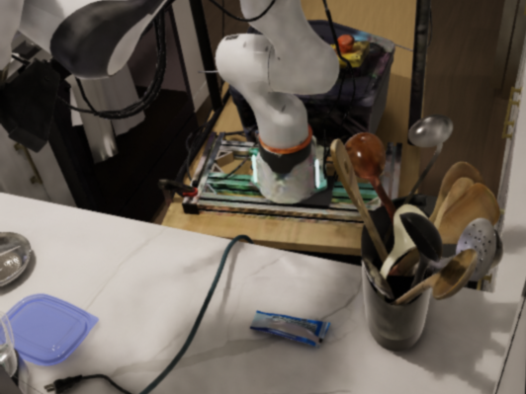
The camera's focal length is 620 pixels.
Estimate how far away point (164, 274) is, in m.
1.133
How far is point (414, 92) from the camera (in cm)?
152.6
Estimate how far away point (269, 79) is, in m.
1.236
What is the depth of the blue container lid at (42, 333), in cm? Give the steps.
Actual size ~ 12.2 cm
Edge pixels: (29, 361), (60, 299)
Size in the image = sqrt((60 - 29)**2 + (361 - 299)**2) = 69 px
Distance from the camera = focal length * actual size / size in the image = 620 * 12.2 / 69 = 109.6 cm
